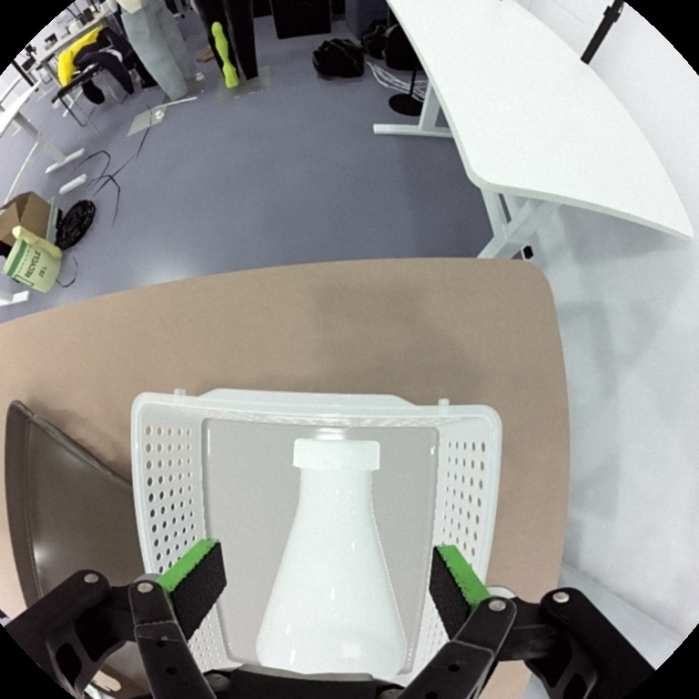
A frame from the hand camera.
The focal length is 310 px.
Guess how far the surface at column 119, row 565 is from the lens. about 7.6 in
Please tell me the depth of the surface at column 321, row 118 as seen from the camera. about 51.9 in
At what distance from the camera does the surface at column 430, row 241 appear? about 46.6 in
